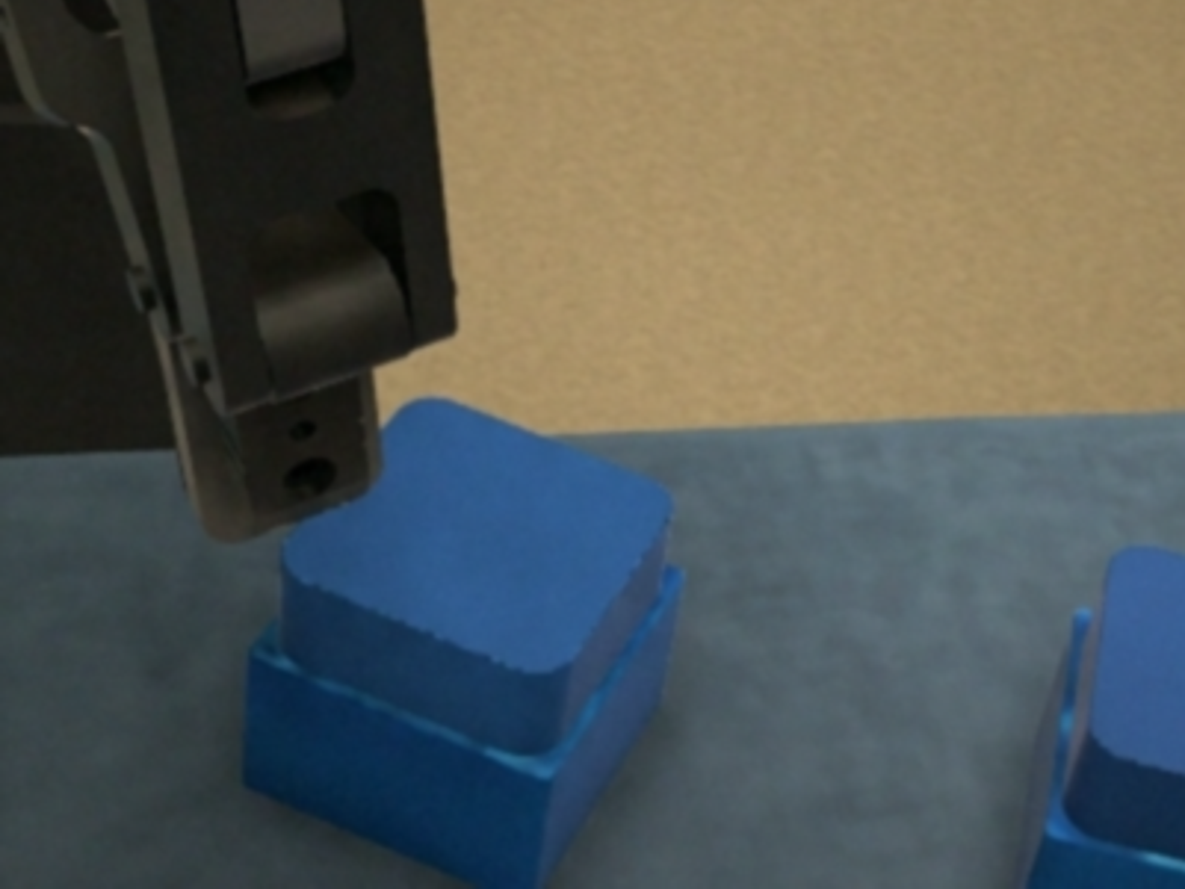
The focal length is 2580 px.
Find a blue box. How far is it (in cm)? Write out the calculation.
Position in the image: (453, 606)
Opposite edges: (382, 847), (546, 437)
Span in pixels = √((546 − 382)² + (847 − 437)²) = 442 px
Physical span ≈ 8.5 cm
Distance from the camera = focal length × physical span ÷ span in pixels = 2580 × 8.5 ÷ 442 = 49.6 cm
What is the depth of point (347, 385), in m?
0.279
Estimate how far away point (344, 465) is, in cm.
28.8
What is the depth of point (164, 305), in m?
0.259
